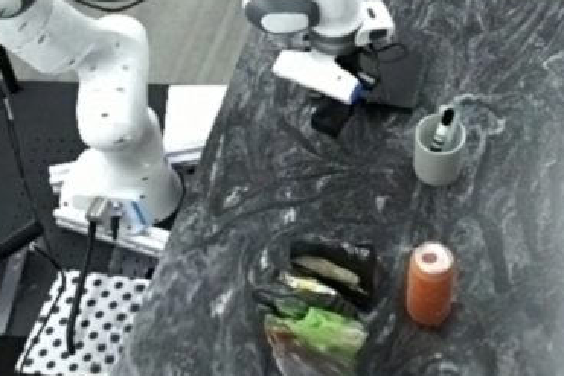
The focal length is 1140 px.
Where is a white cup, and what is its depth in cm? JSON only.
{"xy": [432, 174], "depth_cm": 186.5}
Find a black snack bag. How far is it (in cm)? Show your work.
Pixel: (343, 274)
Edges: (289, 246), (380, 276)
Size in pixels = √((380 - 289)² + (276 - 246)²) = 96 px
Real size ≈ 15.2 cm
Depth = focal length · real size / size in pixels = 1140 · 15.2 / 96 = 180.5 cm
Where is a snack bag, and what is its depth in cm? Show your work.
Pixel: (323, 358)
Edges: (268, 338), (356, 368)
Size in pixels = √((356 - 268)² + (368 - 338)²) = 93 px
Real size ≈ 13.8 cm
Depth = focal length · real size / size in pixels = 1140 · 13.8 / 93 = 169.2 cm
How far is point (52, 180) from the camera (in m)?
2.14
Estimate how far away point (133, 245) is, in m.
2.07
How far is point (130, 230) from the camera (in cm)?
205.3
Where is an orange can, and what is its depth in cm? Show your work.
Pixel: (436, 273)
Edges: (408, 280), (452, 285)
Size in pixels = √((452 - 408)² + (285 - 280)²) = 44 px
Real size ≈ 6.4 cm
Depth = focal length · real size / size in pixels = 1140 · 6.4 / 44 = 165.8 cm
